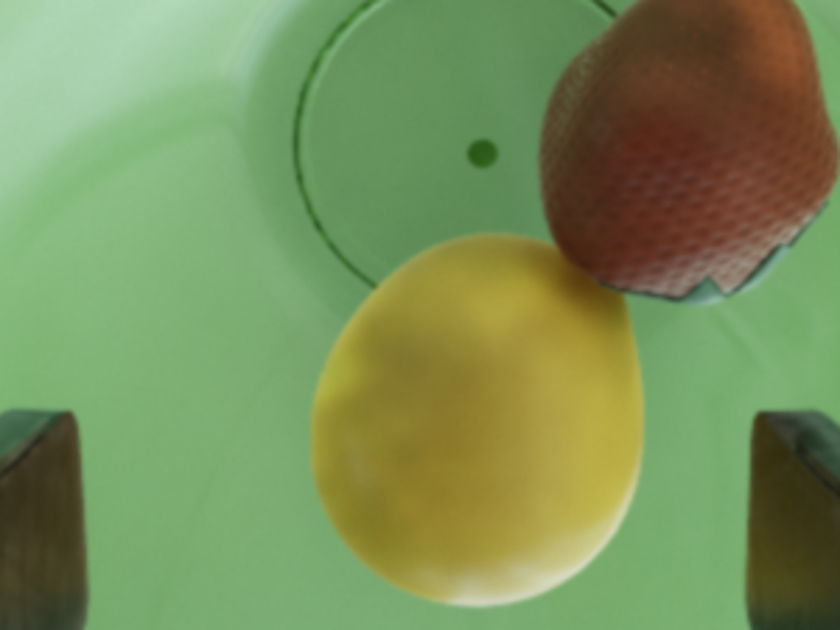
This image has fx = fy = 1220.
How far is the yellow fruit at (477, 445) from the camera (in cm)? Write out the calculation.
Physical size: about 5.7 cm
Edge pixels: (477, 235), (477, 604)
Size in the image = 604 - 235 = 369 px
Distance = focal length * physical size / size in the image = 1220 * 5.7 / 369 = 18.8 cm
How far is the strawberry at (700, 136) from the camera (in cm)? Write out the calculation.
Physical size: about 4.7 cm
Edge pixels: (571, 265), (809, 28)
Size in the image = sqrt((809 - 571)^2 + (265 - 28)^2) = 336 px
Distance = focal length * physical size / size in the image = 1220 * 4.7 / 336 = 17.1 cm
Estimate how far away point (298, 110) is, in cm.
20.7
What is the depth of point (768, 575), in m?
0.111
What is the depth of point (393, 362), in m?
0.181
